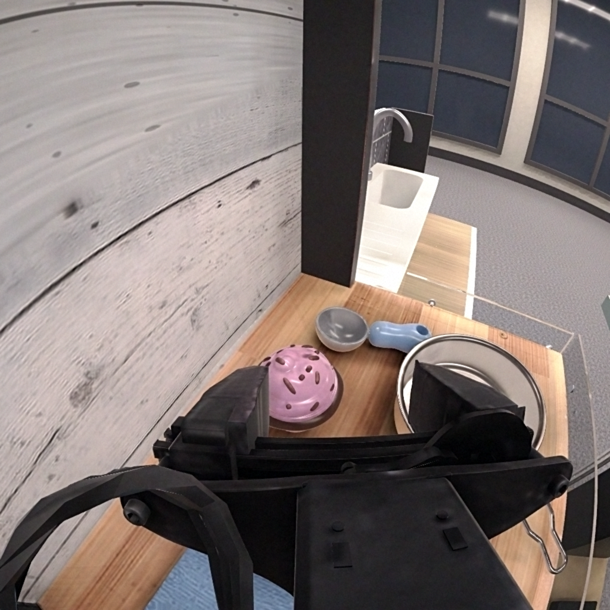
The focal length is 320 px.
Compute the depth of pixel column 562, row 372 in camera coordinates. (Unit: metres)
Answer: 0.197 meters.
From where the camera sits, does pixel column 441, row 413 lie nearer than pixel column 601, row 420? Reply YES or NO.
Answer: YES.
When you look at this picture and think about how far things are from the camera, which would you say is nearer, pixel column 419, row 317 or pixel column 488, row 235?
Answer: Pixel column 419, row 317.
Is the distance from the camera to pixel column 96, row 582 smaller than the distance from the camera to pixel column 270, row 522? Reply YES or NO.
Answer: NO.
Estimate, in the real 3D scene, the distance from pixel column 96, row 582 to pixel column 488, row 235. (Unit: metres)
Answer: 1.987 meters.
